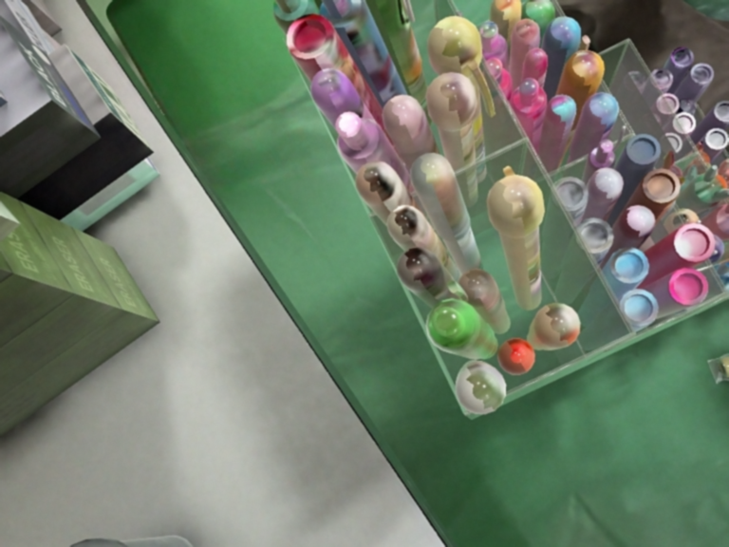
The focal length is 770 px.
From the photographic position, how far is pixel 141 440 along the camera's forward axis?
37.8cm

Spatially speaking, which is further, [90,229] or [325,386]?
[90,229]

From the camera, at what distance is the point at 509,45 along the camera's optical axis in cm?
28.0

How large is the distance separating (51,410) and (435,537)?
199 millimetres

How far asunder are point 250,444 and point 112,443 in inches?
2.75

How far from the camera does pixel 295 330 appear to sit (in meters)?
0.377

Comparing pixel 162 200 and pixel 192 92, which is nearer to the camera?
pixel 162 200

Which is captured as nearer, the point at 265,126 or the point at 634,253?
the point at 634,253

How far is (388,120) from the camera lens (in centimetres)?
17.5

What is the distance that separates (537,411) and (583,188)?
0.296 m

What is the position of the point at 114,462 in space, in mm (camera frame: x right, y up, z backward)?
(-122, -92, -378)

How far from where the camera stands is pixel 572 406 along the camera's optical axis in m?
0.507

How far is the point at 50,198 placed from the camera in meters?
0.351

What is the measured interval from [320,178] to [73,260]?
25.8 cm

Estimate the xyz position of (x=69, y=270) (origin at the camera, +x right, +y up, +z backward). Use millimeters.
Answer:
(-121, 1, -318)

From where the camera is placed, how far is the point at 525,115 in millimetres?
263

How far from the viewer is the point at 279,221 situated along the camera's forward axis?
22.04 inches
